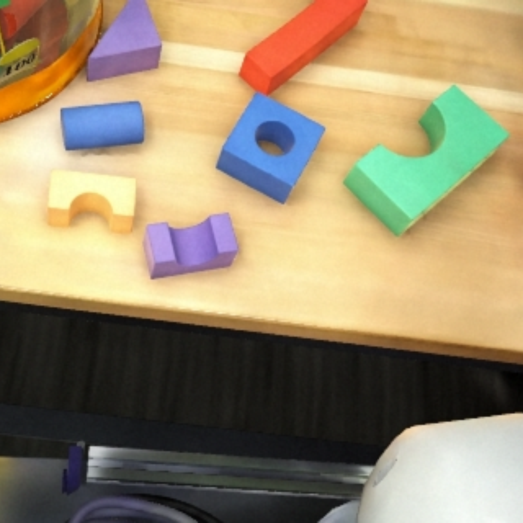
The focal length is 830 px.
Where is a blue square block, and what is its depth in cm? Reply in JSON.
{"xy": [263, 177], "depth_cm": 77.6}
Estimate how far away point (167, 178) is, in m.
0.793
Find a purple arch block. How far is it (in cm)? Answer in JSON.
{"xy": [165, 257], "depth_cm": 71.8}
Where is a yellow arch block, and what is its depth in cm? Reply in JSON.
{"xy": [110, 205], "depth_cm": 73.6}
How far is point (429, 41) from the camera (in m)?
0.902
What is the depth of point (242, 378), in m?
1.813
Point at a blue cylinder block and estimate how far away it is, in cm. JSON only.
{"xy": [97, 134], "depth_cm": 76.7}
